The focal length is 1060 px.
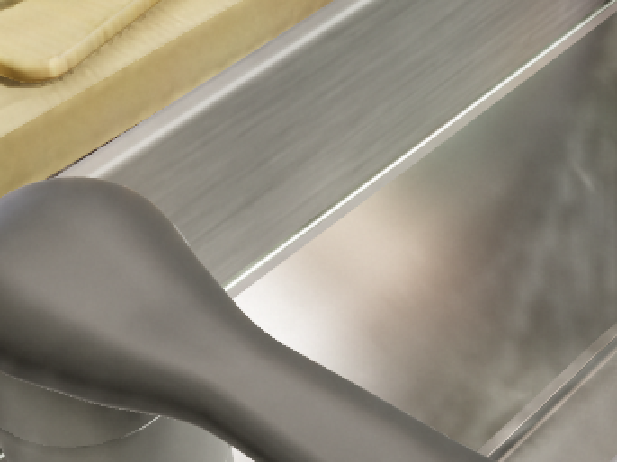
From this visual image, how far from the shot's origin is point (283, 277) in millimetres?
298

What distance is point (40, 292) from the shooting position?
0.157 meters

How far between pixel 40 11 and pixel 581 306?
0.204 m

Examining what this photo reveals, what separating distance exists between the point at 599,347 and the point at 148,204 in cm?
15.0

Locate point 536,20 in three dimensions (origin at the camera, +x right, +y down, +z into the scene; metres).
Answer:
(0.072, -0.067, 0.349)

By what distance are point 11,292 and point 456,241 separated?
0.171 metres

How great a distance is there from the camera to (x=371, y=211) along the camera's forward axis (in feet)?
1.032

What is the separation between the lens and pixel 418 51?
1.003 ft

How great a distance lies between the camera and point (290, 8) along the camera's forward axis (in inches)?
15.71

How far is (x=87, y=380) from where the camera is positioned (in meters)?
0.148

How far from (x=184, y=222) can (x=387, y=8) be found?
79 mm

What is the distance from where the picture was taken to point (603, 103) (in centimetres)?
34.4

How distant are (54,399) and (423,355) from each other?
5.36 inches

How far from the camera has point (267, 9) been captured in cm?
39.0

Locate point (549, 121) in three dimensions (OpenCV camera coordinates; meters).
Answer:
(0.074, -0.034, 0.339)

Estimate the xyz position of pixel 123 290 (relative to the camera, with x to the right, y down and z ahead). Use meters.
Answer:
(-0.027, 0.009, 0.155)

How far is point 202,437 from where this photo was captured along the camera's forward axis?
0.630ft
